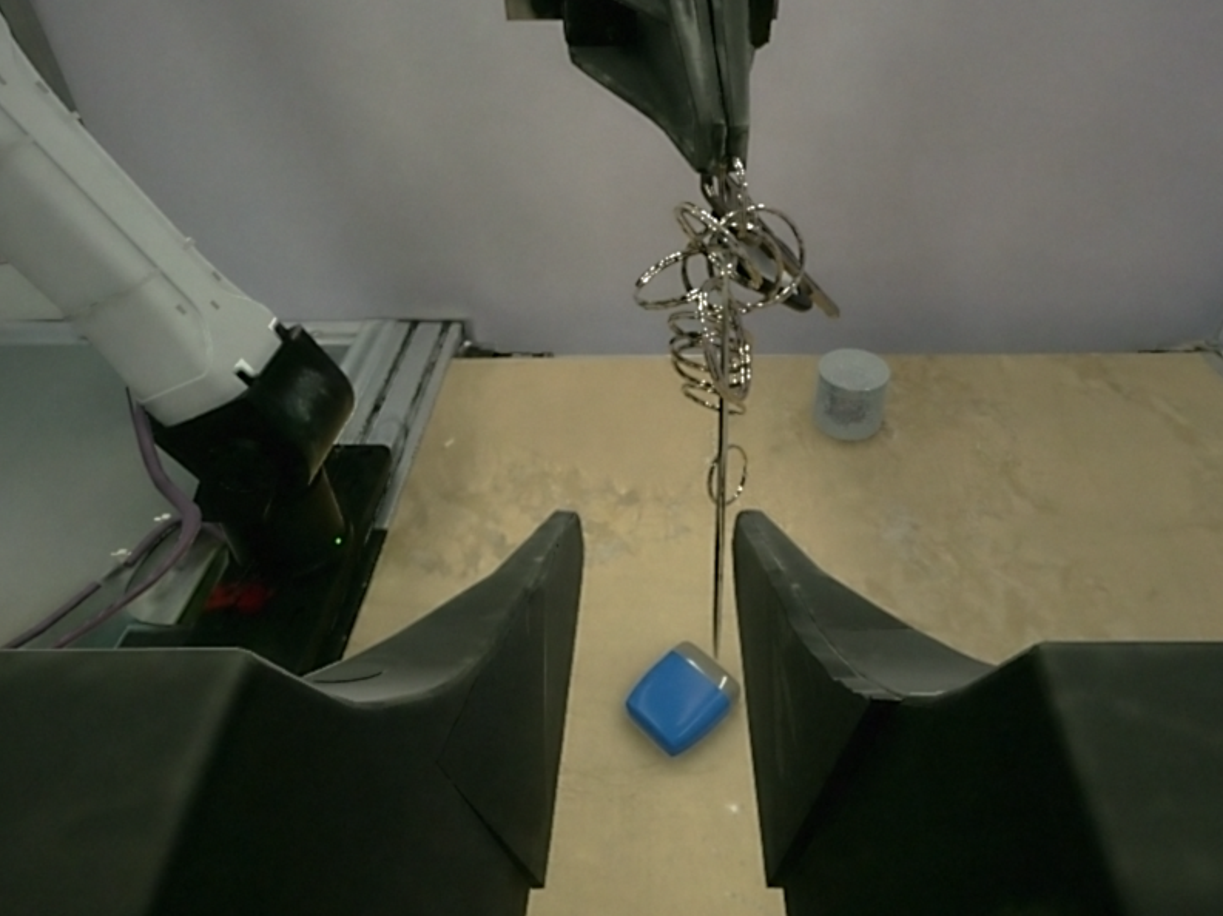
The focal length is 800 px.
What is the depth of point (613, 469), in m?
0.606
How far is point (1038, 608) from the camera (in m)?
0.514
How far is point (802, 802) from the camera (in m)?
0.088
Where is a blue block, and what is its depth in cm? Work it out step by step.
Pixel: (676, 699)
Endpoints: (646, 735), (718, 663)
Apparent span = √((718 - 646)² + (735 - 663)²) = 102 px
Real span ≈ 5.4 cm
Depth = focal length · real span / apparent span = 800 · 5.4 / 102 = 42.4 cm
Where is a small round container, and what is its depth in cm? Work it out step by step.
Pixel: (827, 407)
Endpoints: (813, 407), (881, 417)
Apparent span = √((881 - 813)² + (417 - 407)²) = 69 px
Real span ≈ 5.5 cm
Depth = focal length · real span / apparent span = 800 · 5.5 / 69 = 63.8 cm
